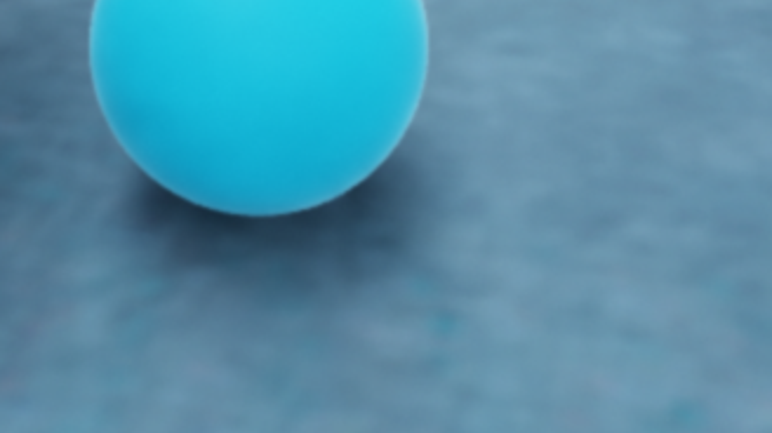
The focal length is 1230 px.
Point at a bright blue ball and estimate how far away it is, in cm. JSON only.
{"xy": [281, 76], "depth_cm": 20.1}
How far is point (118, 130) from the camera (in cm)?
22.0
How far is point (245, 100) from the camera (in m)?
0.202
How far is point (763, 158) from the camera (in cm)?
25.3
